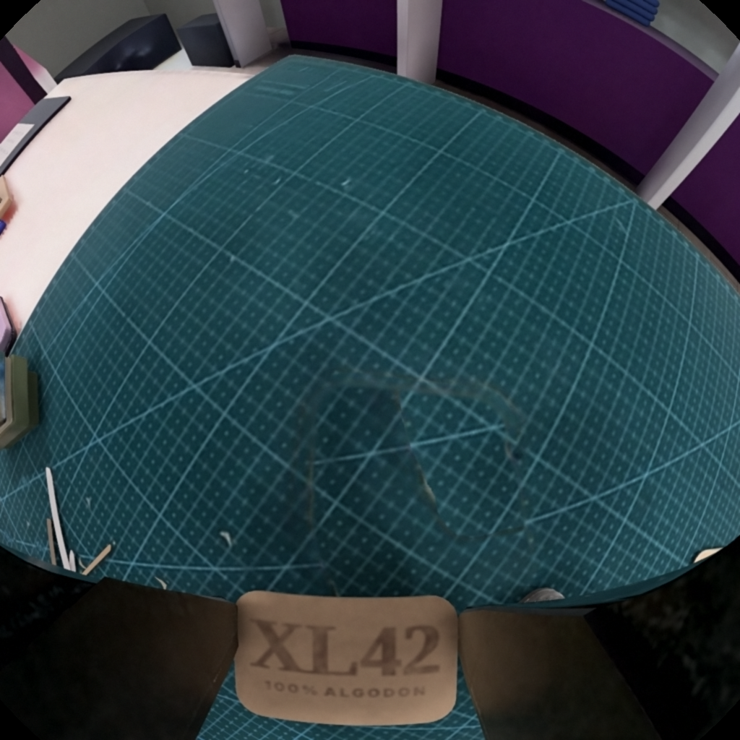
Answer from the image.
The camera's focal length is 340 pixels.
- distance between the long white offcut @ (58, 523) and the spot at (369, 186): 216 millimetres
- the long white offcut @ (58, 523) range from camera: 103 millimetres
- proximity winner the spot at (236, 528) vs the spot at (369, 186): the spot at (236, 528)
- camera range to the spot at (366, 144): 143 millimetres
